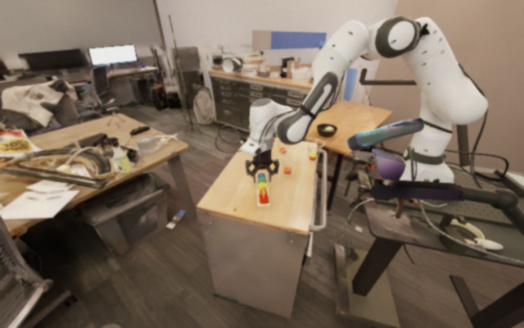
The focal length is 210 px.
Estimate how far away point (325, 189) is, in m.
0.968
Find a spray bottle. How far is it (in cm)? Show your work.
Pixel: (124, 169)
Opposite edges: (112, 137), (128, 173)
Apparent size = √((128 − 112)² + (173 − 137)²) = 39 px
Physical size ≈ 23.9 cm
Distance from the camera = focal length × physical size / apparent size = 210 × 23.9 / 39 = 128.7 cm
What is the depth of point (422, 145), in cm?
78.0
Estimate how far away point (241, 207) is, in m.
0.837
